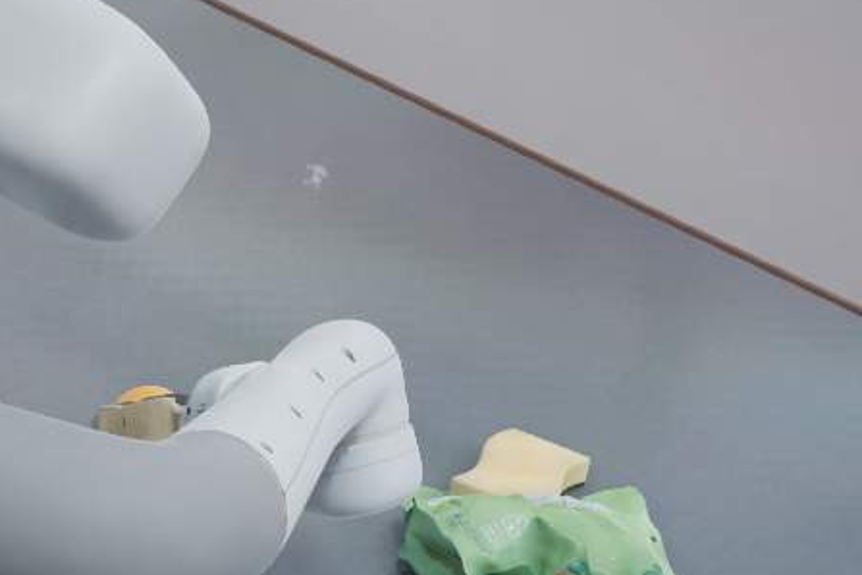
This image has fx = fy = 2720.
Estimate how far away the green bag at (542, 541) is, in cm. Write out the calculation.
Real size ≈ 19.6 cm
Endpoints: (409, 523), (667, 559)
Size in the image = √((667 - 409)² + (559 - 523)²) = 260 px
Distance from the camera = focal length × real size / size in the image = 2720 × 19.6 / 260 = 205.0 cm
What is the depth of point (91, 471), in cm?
137.5
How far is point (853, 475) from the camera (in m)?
2.203
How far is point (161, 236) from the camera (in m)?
2.408
